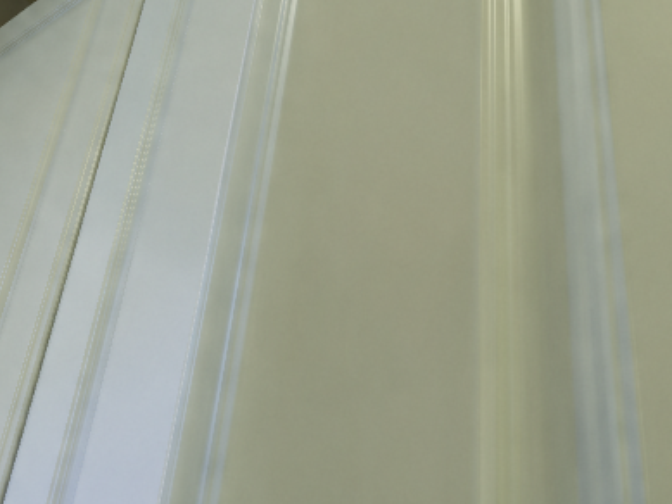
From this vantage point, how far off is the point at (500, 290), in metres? 0.211 meters
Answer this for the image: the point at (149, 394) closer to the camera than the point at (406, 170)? no
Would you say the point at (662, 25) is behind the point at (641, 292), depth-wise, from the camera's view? yes
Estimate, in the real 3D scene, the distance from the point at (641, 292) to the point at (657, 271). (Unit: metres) 0.006 meters
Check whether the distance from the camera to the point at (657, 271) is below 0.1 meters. no
